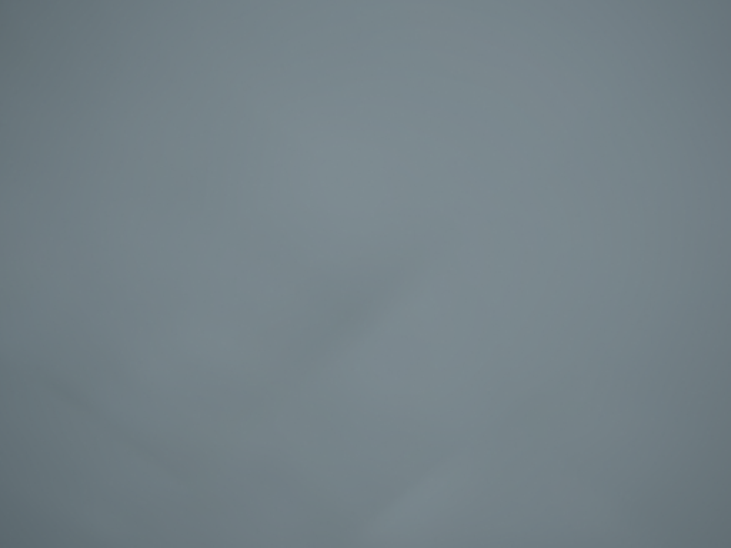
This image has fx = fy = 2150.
> Where along the depth axis is the spot at pixel x=177, y=170, counting from the camera?
3.26 m
> Where along the depth axis is the spot at pixel x=671, y=146, counting from the camera?
3.07 m
> Where along the depth axis is the spot at pixel x=561, y=296, counting from the camera?
3.27 m
